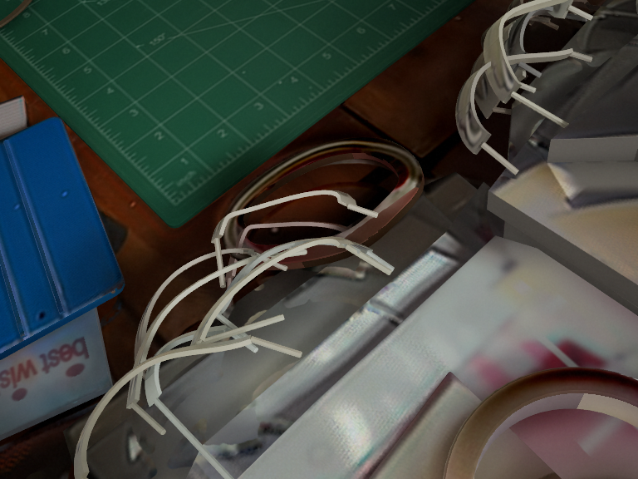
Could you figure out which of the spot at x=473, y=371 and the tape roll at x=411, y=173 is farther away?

the tape roll at x=411, y=173

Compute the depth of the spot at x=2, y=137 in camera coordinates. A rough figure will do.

43 cm

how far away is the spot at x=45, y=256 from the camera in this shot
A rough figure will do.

37 cm

